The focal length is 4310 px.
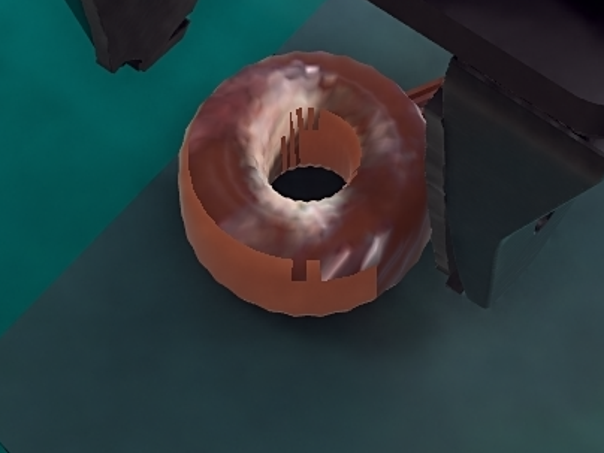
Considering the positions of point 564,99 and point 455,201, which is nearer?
point 564,99

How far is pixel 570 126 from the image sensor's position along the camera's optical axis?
1.471ft

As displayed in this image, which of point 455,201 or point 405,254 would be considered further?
point 405,254

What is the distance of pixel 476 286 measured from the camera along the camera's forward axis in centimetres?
51.9

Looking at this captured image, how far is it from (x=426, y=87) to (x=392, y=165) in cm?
1.7

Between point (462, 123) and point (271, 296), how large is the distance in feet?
0.265

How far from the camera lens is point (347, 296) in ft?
1.768

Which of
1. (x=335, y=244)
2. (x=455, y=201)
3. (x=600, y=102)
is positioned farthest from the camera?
(x=335, y=244)

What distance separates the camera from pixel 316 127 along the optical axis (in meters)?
0.544

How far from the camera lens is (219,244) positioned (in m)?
0.535

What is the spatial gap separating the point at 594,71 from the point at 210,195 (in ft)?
0.324

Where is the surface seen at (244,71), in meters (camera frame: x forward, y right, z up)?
(0.544, -0.007, 0.020)

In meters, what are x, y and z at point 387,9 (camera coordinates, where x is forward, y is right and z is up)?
(0.454, 0.009, 0.023)

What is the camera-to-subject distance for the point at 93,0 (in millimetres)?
515

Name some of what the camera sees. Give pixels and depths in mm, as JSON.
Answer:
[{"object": "copper coil", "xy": [341, 236], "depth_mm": 532}]

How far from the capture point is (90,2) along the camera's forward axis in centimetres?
51.6

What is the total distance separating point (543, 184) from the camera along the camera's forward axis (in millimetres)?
464

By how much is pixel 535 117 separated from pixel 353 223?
0.277ft
